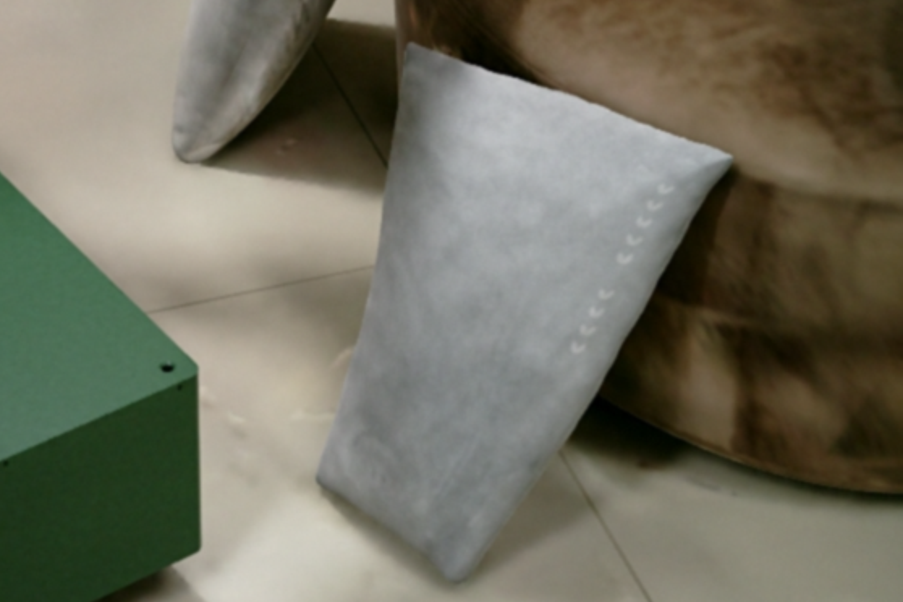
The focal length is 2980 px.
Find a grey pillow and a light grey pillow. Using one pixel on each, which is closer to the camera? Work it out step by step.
Grey pillow: pixel (449, 442), depth: about 241.0 cm
Light grey pillow: pixel (235, 4), depth: about 281.6 cm
Depths: 241.0 < 281.6
Closer: grey pillow
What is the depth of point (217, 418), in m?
2.630
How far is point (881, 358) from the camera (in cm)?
239.8
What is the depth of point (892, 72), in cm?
234.7
